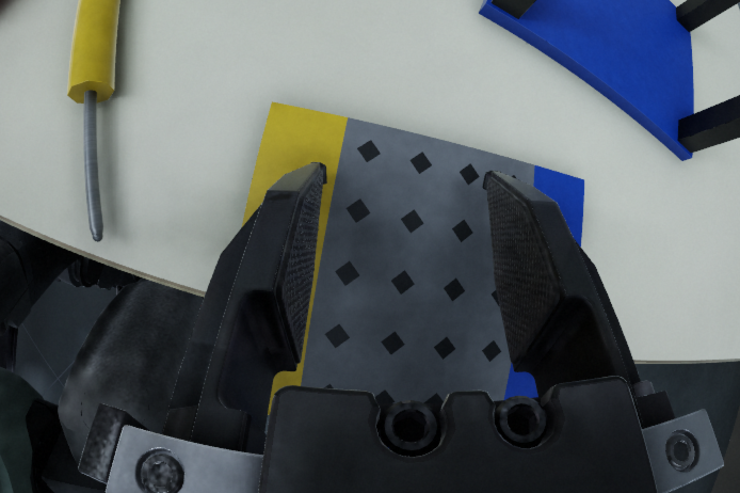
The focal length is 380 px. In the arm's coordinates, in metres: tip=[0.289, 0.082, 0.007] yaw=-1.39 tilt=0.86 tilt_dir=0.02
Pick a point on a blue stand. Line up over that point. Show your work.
Blue stand: pixel (627, 32)
Where the gripper would land: (388, 192)
Offset right in the picture: about 0.128 m
Offset up in the picture: about 0.098 m
Picture right, in the arm's axes = (cos(yaw), sin(yaw)) = (cos(-1.39), sin(-1.39)) = (0.180, -0.984)
Picture up, in the arm's axes = (-sin(yaw), cos(yaw)) = (0.984, 0.180)
Move = offset right * picture right + offset up * picture up = 0.128 * (0.180, -0.984) + 0.098 * (0.984, 0.180) = (0.119, -0.108) m
Goal = tip + move = (0.289, 0.082) + (0.119, -0.108) = (0.408, -0.026) m
Length of the move = sqrt(0.119^2 + (-0.108)^2) = 0.161 m
Lined up to begin with (within 0.02 m)? 0.161 >= 0.02, so no
